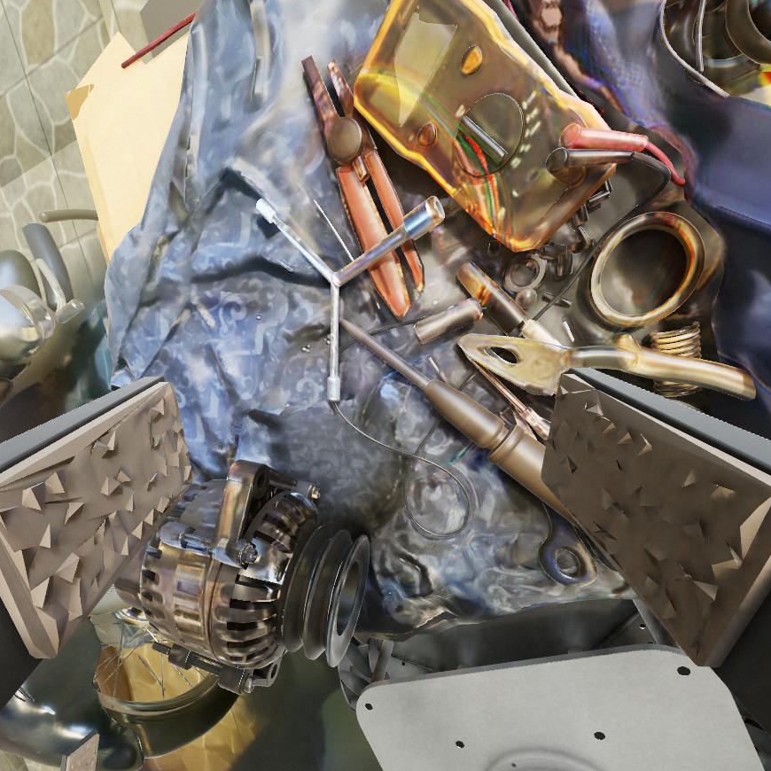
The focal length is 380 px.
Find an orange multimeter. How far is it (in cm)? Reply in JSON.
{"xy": [417, 88], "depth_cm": 22.1}
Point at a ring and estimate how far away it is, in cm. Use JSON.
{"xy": [670, 219], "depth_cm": 21.4}
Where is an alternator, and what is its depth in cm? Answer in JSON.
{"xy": [277, 582], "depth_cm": 25.0}
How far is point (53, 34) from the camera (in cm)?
92.9
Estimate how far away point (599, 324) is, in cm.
24.4
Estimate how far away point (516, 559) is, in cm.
30.0
